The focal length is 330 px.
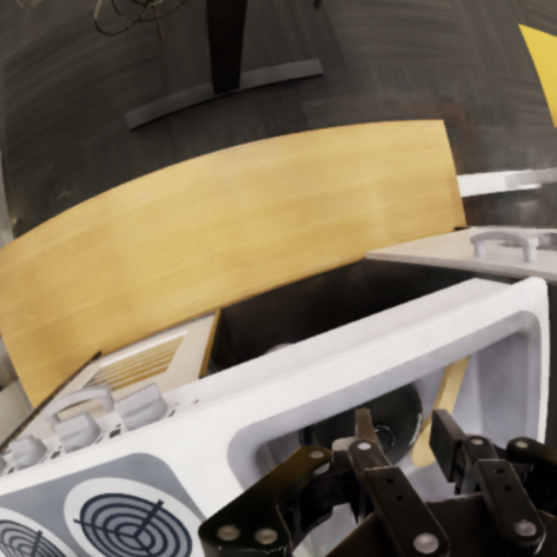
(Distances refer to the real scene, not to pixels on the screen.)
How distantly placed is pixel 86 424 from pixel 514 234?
0.420 meters

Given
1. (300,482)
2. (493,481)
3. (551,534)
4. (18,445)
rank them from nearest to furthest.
(551,534), (493,481), (300,482), (18,445)

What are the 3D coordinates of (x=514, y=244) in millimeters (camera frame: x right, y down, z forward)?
(287, -55, 338)

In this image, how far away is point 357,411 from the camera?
144 mm

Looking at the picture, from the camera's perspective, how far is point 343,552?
0.184 feet

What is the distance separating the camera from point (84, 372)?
20.65 inches

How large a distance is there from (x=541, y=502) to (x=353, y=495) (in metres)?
0.076

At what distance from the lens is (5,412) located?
2.054ft

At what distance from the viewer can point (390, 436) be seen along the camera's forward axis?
0.771ft

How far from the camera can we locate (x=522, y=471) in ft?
0.271

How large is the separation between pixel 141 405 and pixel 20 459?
0.140 meters

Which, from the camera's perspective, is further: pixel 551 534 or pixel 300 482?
pixel 300 482

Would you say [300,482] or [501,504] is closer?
[501,504]

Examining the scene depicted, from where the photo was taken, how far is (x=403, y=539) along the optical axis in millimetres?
50

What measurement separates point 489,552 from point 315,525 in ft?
0.211

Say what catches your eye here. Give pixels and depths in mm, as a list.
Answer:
- fridge door [544, 256]: 264 mm
- hob knob [139, 411]: 217 mm

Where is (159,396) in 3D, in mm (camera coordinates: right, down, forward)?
(-93, 84, 230)

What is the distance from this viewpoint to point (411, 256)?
45.3 centimetres
